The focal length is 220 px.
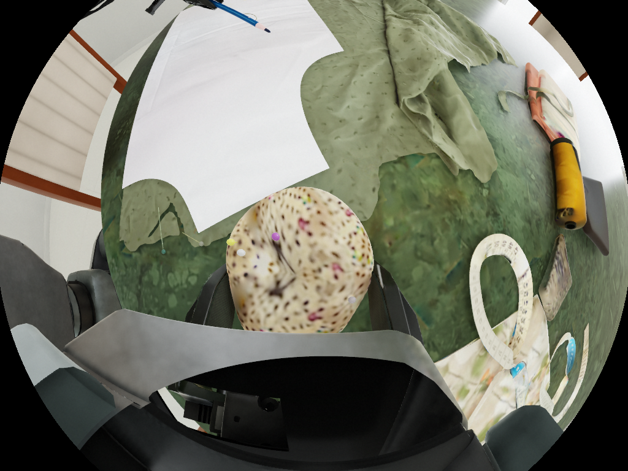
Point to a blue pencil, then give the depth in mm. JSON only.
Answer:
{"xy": [245, 17], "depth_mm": 149}

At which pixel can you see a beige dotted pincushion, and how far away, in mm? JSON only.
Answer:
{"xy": [275, 267], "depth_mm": 103}

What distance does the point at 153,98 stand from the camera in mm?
179

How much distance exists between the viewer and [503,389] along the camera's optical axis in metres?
0.13

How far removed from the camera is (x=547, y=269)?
14.6 cm

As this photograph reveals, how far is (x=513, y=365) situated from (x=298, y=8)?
0.52 metres

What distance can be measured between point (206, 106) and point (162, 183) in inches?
3.42

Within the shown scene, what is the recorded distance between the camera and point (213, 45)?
18.8 cm

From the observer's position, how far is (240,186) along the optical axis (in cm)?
16.1

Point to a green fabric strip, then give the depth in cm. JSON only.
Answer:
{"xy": [502, 100], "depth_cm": 17.4}

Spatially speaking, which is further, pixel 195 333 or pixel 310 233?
pixel 310 233

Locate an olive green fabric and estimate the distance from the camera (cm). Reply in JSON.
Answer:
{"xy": [348, 89], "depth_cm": 17.5}

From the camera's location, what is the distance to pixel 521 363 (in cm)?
12.4

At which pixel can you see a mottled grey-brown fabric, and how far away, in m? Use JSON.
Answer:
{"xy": [551, 296], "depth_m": 0.134}

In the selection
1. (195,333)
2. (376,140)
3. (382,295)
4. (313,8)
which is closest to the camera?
(195,333)

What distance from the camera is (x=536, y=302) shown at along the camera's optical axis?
0.14m

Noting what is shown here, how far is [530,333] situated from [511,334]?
4.3 cm

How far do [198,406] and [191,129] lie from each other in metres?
0.21

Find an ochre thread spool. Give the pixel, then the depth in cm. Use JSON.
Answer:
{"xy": [559, 215], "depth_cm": 14.0}

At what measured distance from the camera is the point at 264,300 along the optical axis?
102 millimetres

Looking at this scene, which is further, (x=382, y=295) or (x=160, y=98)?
(x=160, y=98)

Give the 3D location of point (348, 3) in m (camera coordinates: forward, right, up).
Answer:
(0.203, 0.054, 0.365)

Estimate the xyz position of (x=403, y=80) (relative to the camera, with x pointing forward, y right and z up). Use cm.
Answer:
(17.6, 9.4, 16.2)
